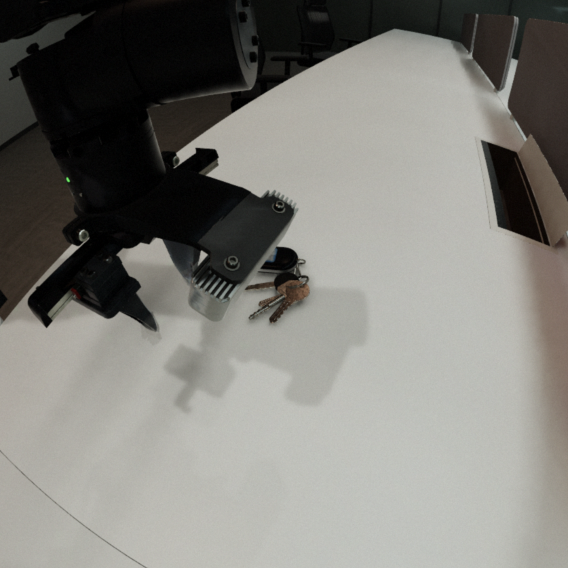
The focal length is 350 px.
camera range to the cable hatch lid at <547, 184>:
47.3 cm.
foreground pick, point <381, 414> vs point <139, 358>:
Point <381, 414>.
range offset point <349, 107> behind point <385, 402>:
48.9 cm.
point <39, 326> depth:
33.2 cm.
